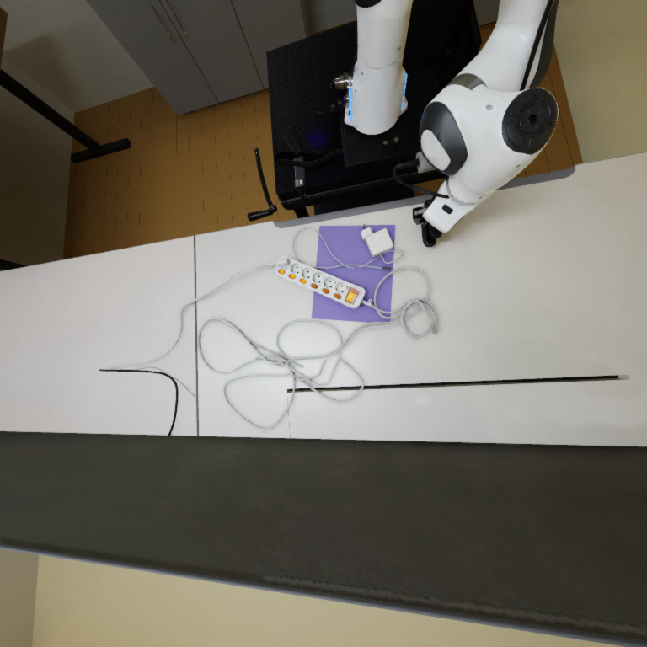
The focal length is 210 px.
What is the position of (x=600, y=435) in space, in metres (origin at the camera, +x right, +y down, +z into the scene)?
(0.714, 0.290, 0.531)

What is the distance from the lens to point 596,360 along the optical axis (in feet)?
1.80

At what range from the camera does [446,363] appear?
0.61 meters

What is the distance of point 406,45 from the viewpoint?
0.67 metres

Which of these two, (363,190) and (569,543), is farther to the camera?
(363,190)

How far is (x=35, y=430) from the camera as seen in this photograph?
854mm

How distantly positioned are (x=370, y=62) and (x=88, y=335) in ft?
4.36

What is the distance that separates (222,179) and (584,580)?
234.1 cm

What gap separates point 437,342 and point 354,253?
1.262ft

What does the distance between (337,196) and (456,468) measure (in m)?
0.85

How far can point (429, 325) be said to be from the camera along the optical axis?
55.5 centimetres

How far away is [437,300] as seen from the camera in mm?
634

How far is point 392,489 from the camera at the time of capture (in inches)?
16.09

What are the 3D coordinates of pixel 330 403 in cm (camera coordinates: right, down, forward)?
(2.3, 25.7, 65.8)

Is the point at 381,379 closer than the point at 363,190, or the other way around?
the point at 381,379

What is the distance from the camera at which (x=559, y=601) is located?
225mm

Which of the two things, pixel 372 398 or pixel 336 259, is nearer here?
pixel 372 398

